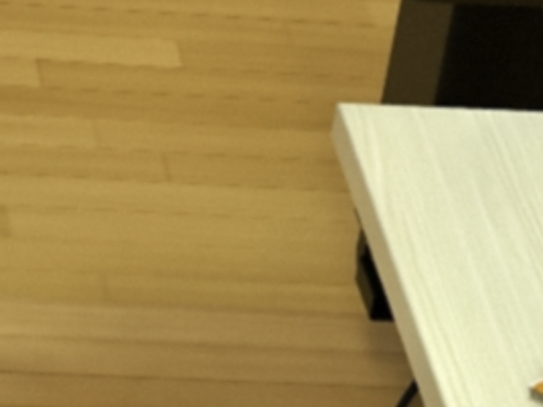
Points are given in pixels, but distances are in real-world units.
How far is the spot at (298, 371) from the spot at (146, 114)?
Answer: approx. 0.47 m
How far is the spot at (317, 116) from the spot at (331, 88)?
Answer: approx. 0.07 m
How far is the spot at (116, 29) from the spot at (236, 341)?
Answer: approx. 0.59 m
